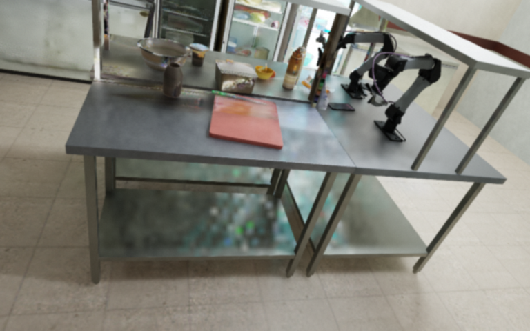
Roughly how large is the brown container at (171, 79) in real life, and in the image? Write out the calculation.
Physical size ≈ 16.2 cm
Edges: (173, 62), (173, 97)
Apparent size = 97 - 62 = 35 px
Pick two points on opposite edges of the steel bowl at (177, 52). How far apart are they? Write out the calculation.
Physical size ≈ 24.4 cm
Edges: (141, 54), (188, 54)
Apparent size = 188 - 141 = 47 px
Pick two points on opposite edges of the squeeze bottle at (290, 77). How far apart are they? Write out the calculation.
Physical size ≈ 19.6 cm
Edges: (287, 90), (296, 57)
Apparent size = √((296 - 287)² + (90 - 57)²) = 34 px
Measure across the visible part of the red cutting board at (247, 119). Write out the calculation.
Physical size ≈ 32.7 cm
Edges: (211, 113), (280, 125)
Apparent size = √((280 - 211)² + (125 - 113)²) = 70 px
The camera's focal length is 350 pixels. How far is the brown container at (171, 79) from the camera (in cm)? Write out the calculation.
Distance from the camera = focal length × physical size / apparent size = 350 × 16.2 / 35 = 162.0 cm
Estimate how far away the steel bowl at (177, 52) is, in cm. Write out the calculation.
Distance from the camera = focal length × physical size / apparent size = 350 × 24.4 / 47 = 181.7 cm
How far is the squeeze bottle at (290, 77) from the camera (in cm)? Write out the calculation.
Distance from the camera = focal length × physical size / apparent size = 350 × 19.6 / 34 = 201.8 cm
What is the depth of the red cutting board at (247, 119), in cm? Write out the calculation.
Distance from the camera = focal length × physical size / apparent size = 350 × 32.7 / 70 = 163.5 cm
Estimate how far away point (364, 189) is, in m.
2.660
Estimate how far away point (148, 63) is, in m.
1.853
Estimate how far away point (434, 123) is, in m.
2.293
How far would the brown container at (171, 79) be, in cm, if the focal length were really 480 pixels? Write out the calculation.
Distance from the camera = focal length × physical size / apparent size = 480 × 16.2 / 35 = 222.2 cm
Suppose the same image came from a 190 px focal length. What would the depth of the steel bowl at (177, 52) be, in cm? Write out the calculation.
Distance from the camera = focal length × physical size / apparent size = 190 × 24.4 / 47 = 98.6 cm
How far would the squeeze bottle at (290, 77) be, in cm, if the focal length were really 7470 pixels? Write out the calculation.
Distance from the camera = focal length × physical size / apparent size = 7470 × 19.6 / 34 = 4306.2 cm
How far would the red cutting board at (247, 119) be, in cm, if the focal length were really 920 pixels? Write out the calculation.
Distance from the camera = focal length × physical size / apparent size = 920 × 32.7 / 70 = 429.8 cm
